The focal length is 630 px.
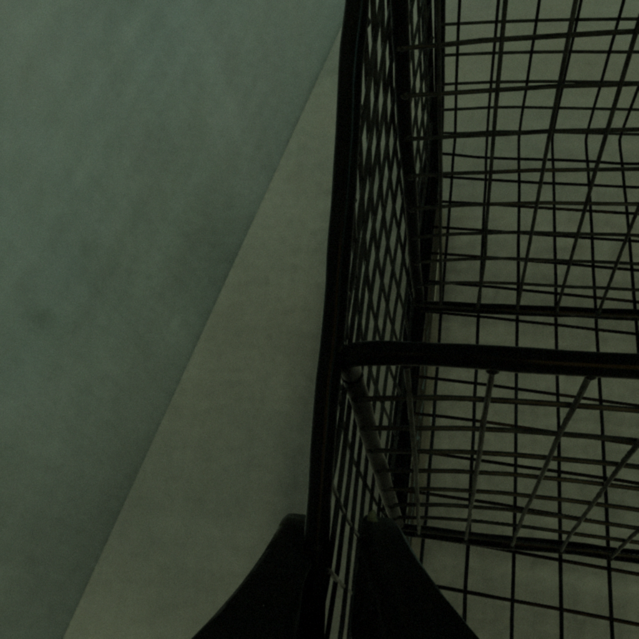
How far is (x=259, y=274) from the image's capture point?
0.303 metres

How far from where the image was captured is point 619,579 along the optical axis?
0.212 m

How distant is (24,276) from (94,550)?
11.7cm

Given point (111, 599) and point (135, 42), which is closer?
point (135, 42)

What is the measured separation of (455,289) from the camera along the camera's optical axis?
28.1 centimetres

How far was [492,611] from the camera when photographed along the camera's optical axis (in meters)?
0.213

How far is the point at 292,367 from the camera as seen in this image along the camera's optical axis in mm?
274

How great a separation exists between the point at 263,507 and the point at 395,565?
6.38 inches

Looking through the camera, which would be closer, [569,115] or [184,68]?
[184,68]

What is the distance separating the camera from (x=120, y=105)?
20.9cm

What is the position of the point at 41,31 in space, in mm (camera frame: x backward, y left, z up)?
(-172, 76, 78)

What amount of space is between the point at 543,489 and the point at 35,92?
211mm

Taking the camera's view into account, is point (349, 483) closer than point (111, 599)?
Yes

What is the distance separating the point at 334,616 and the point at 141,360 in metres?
0.119

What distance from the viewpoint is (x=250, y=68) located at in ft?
0.954

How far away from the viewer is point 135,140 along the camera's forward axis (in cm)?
21.9

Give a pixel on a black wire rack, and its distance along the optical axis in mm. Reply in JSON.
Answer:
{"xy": [429, 239], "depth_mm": 236}

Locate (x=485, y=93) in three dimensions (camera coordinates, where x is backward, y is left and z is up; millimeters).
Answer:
(-342, -90, 122)
